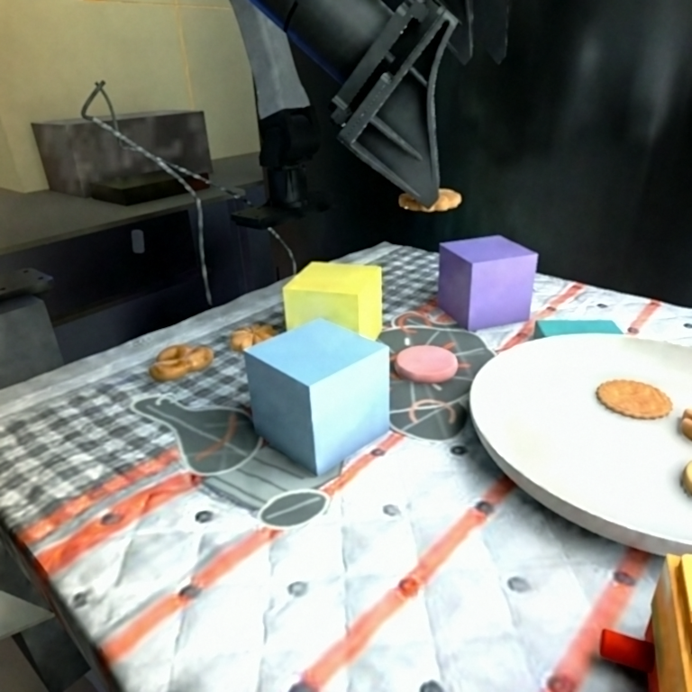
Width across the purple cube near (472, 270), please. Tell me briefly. 3.2 inches
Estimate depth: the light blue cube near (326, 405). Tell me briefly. Estimated at 11.2 inches.
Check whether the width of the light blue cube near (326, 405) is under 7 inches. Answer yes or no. Yes.
